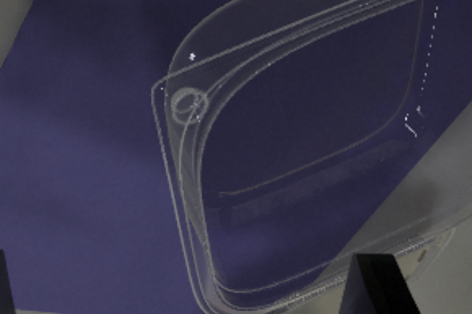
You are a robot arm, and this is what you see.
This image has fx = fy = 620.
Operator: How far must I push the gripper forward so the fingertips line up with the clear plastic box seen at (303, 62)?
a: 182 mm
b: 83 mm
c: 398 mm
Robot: a
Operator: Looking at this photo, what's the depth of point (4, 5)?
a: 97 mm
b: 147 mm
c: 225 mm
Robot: c
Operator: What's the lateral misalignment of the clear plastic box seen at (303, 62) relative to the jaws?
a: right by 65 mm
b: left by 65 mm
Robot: a
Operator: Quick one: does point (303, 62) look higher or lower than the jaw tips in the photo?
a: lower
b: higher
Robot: b
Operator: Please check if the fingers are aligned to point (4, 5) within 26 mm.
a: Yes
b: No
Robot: b
